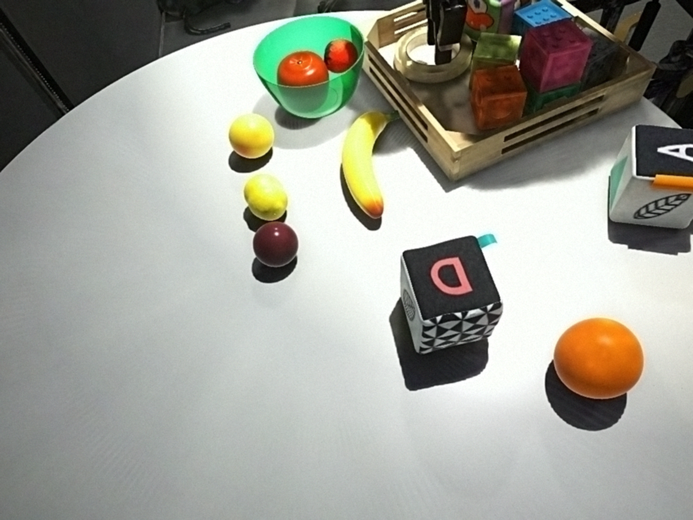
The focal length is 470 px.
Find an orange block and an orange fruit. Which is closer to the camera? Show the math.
Orange block: pixel (491, 84), depth ≈ 58.8 cm
Orange fruit: pixel (589, 369), depth ≈ 38.6 cm
Depths: 38.6 < 58.8
Closer: orange fruit
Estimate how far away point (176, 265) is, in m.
0.568
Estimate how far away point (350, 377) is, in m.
0.468
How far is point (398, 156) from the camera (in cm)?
61.7
